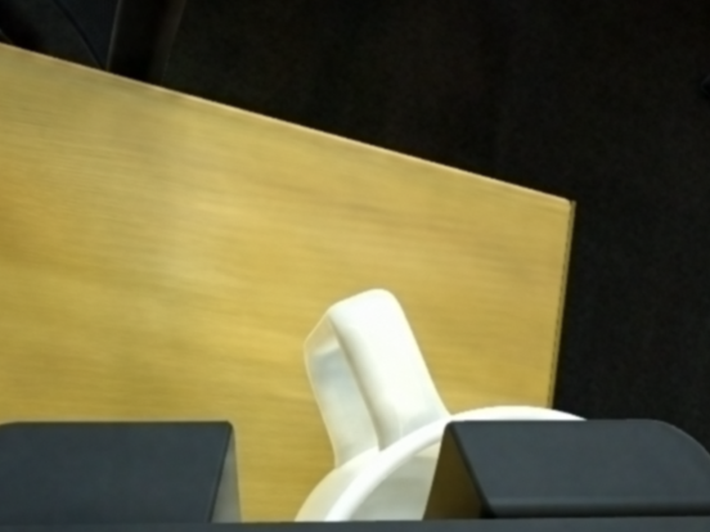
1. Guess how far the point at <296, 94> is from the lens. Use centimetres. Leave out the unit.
108.9
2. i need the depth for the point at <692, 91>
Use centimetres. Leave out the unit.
129.5
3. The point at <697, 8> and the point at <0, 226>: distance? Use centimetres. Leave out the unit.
143.7
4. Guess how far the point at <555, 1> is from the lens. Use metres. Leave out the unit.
1.254
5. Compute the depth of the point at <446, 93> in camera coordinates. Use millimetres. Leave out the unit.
1160
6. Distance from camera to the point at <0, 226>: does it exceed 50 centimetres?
no
